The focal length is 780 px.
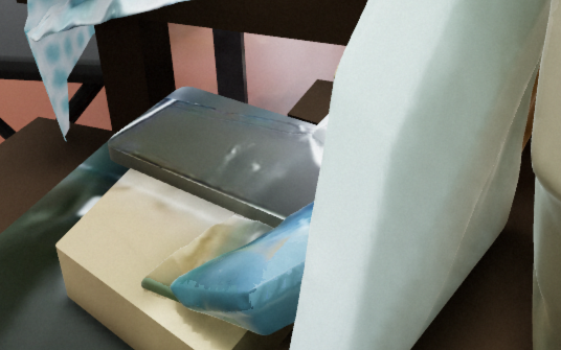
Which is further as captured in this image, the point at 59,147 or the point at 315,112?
the point at 59,147

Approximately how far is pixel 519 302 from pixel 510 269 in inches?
0.73

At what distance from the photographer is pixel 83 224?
0.337 meters

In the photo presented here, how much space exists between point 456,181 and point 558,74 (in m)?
0.054

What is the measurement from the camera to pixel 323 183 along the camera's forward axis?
0.210m

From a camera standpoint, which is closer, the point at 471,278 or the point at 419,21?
the point at 419,21

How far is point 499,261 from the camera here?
0.294m

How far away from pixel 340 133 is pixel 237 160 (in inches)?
6.24

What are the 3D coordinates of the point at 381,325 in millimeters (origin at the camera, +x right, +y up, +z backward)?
(28, -42, -214)

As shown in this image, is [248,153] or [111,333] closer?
[111,333]

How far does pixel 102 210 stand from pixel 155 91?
0.723 feet

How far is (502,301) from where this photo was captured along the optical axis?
0.903 feet

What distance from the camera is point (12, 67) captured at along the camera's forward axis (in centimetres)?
87.5

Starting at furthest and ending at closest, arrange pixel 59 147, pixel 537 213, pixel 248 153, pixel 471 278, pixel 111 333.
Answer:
pixel 59 147 > pixel 248 153 > pixel 111 333 > pixel 471 278 > pixel 537 213

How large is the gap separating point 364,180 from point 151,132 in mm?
204

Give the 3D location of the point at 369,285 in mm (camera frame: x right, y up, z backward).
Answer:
(24, -30, -207)

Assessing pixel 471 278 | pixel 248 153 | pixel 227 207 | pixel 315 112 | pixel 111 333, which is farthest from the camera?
pixel 315 112

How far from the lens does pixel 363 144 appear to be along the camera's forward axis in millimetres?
207

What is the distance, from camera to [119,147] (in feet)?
1.238

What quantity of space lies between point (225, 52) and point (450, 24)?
3.278ft

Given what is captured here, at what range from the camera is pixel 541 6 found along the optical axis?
9.71 inches

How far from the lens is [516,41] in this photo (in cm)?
24.0

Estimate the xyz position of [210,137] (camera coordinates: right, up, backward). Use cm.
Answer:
(-3.4, 1.8, -38.2)
